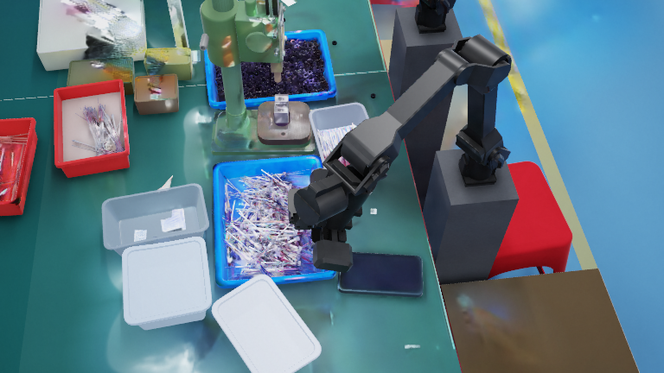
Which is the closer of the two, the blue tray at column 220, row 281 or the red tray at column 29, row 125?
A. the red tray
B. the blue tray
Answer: B. the blue tray
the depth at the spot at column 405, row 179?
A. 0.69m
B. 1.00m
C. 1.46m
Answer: C. 1.46m
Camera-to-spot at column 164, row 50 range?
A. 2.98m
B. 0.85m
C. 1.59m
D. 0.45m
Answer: C. 1.59m
